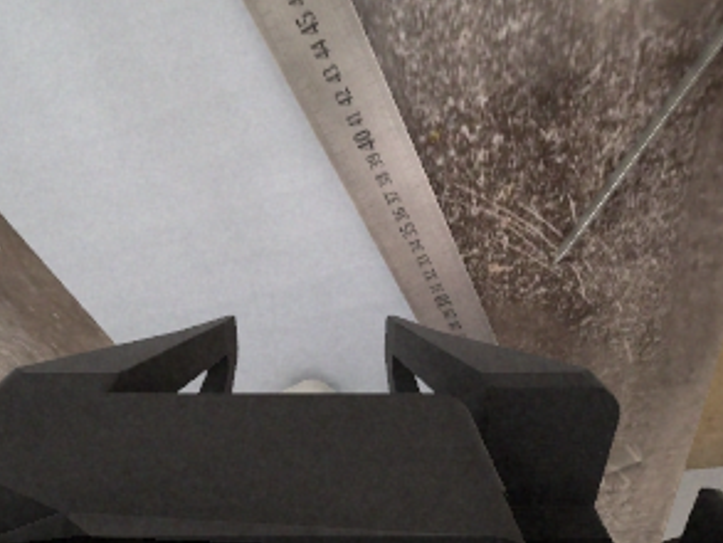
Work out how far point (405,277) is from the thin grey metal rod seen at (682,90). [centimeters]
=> 13.5 cm
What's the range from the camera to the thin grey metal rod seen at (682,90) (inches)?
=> 7.2 in
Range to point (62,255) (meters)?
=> 0.227 m
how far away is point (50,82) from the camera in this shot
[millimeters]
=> 173 mm
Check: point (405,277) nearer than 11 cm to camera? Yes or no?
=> no
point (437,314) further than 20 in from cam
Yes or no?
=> no
